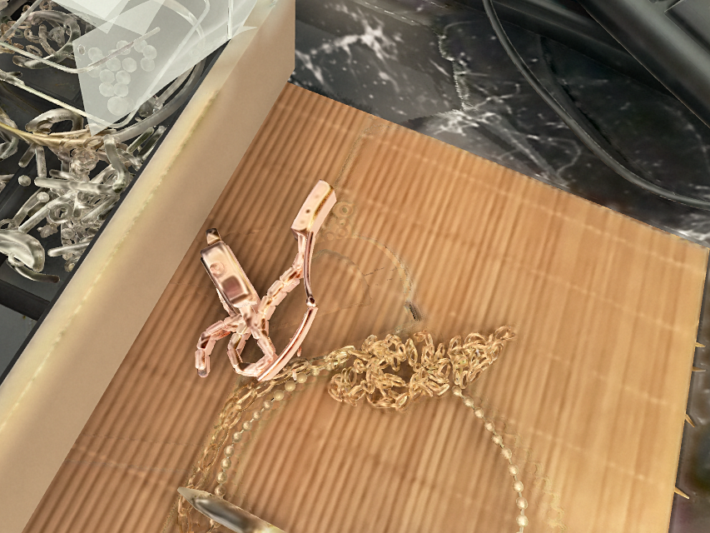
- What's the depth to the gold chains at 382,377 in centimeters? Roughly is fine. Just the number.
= 15
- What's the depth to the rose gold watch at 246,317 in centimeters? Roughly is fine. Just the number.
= 14
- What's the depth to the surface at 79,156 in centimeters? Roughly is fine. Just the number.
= 14
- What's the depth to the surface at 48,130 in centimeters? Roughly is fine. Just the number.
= 15
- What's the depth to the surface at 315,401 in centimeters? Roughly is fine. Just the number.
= 15
